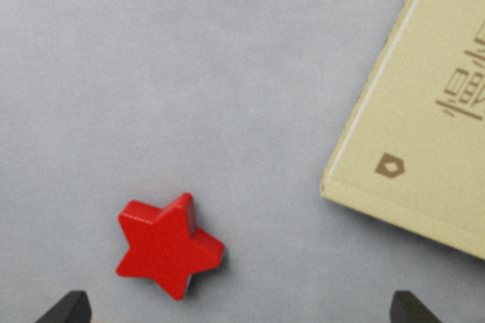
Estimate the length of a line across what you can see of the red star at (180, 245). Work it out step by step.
Real size ≈ 5.5 cm
Opposite edges: (128, 243), (225, 248)
Size in the image = √((225 - 128)² + (248 - 243)²) = 97 px
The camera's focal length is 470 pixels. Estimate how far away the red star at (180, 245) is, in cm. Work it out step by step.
Distance from the camera = focal length · real size / size in the image = 470 · 5.5 / 97 = 26.6 cm
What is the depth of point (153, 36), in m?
0.23
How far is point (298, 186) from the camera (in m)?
0.26
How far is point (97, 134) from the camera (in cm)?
26.2
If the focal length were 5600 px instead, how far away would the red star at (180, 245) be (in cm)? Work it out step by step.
Distance from the camera = focal length · real size / size in the image = 5600 · 5.5 / 97 = 317.5 cm
